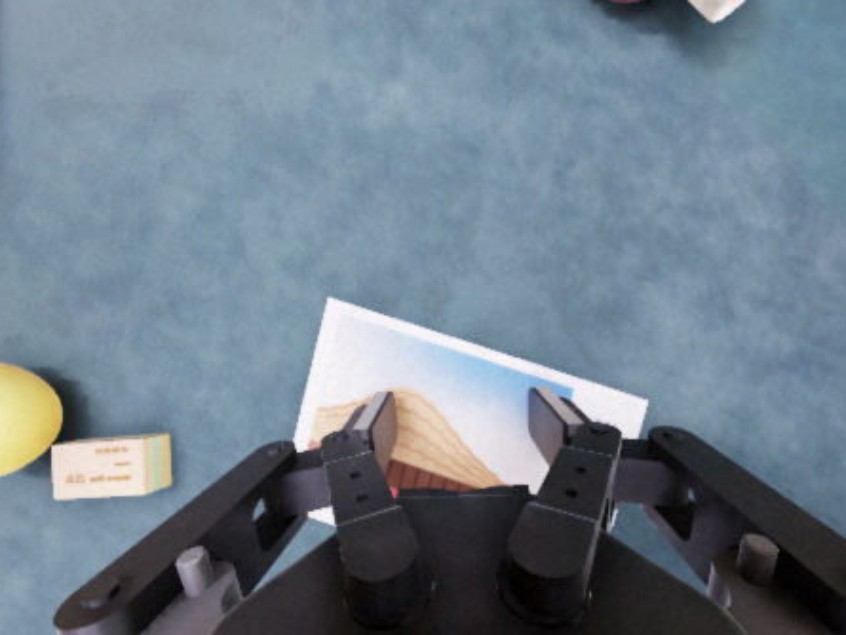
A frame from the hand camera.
How wide is the rectangular block at x=88, y=472 where the fingers would close on it?
(1) 2.5 centimetres
(2) 4.9 centimetres
-> 1
The rectangular block at x=88, y=472 is how far from the camera?
(1) 15.9 centimetres
(2) 7.7 centimetres
-> 1
